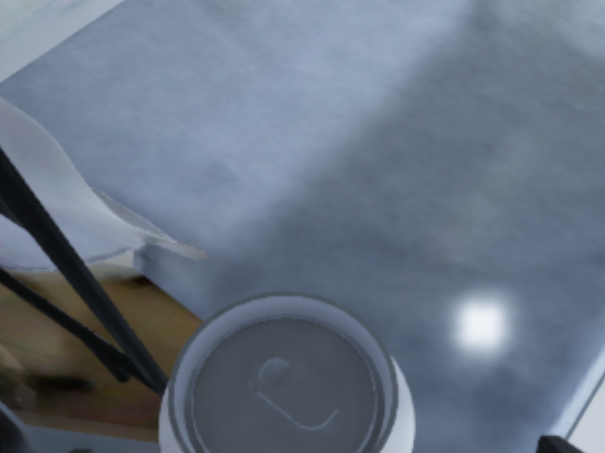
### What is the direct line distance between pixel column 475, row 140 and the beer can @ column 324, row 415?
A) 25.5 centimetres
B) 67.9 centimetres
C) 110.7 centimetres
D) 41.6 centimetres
A)

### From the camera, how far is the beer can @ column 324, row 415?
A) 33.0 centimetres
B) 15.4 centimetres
B)

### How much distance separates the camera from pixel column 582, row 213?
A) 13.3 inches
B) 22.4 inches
A)

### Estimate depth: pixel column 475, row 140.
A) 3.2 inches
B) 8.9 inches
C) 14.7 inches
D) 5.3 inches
C)

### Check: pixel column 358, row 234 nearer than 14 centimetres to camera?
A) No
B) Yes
A)

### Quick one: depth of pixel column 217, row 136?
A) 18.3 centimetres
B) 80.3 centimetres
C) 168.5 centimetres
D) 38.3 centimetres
D)

